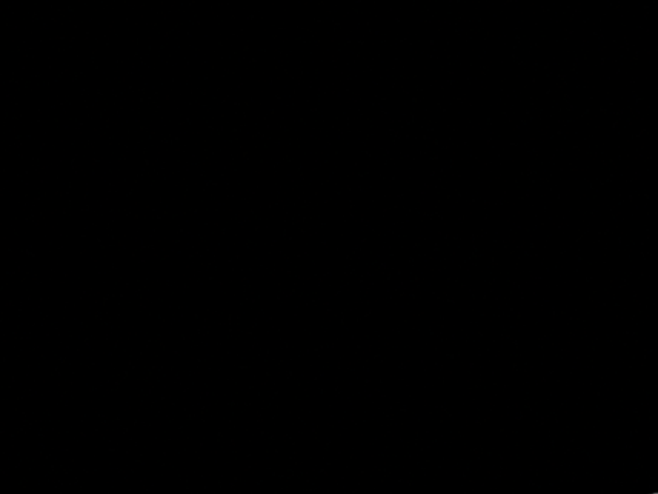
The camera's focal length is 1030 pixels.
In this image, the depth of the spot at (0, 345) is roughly 2.1 m.
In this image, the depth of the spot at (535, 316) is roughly 2.4 m.
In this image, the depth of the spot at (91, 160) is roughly 2.0 m.
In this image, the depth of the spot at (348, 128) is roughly 2.1 m.
